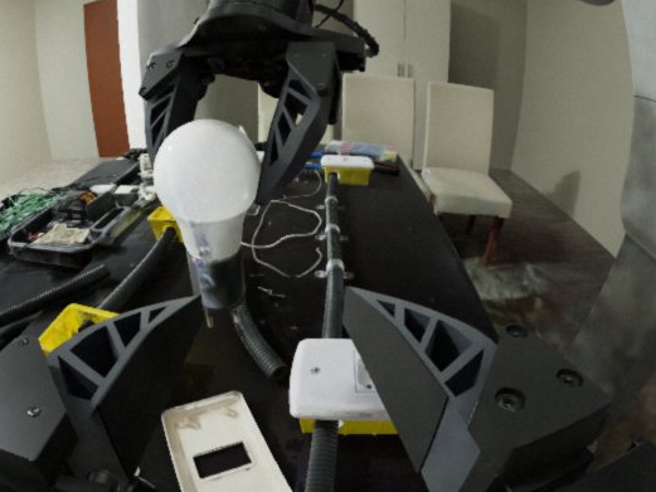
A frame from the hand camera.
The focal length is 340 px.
Question: How far is the short loose grey conduit at (252, 342) from where the picture was taken?
[a] 316 mm
[b] 205 mm
Answer: a

Question: Along the approach vector, what's the offset from the TCP to the light bulb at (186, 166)?
[a] 47 mm
[b] 101 mm
Answer: a

Question: To grab the light bulb, do I steer left or right?
[a] left
[b] right
Answer: a

Question: Can you confirm the short loose grey conduit at (252, 342) lies to the right of the end effector?
[a] No
[b] Yes
Answer: a

Question: what's the in-plane offset to pixel (202, 22) from the tool tip's line
[a] left: 40 mm and down: 132 mm
[b] left: 40 mm and up: 132 mm
[c] right: 40 mm and down: 132 mm
[d] right: 40 mm and up: 132 mm
Answer: b

Question: Check whether pixel (204, 74) sits less than 300 mm away from the jaw tips.
[a] Yes
[b] No
Answer: a

Question: Is it a move to the right to line the TCP up with pixel (217, 282)?
[a] No
[b] Yes
Answer: a

Question: How far does the hand have to reach forward to get level with pixel (217, 282)?
[a] 120 mm
[b] 26 mm
[c] 72 mm
[d] 43 mm
Answer: c

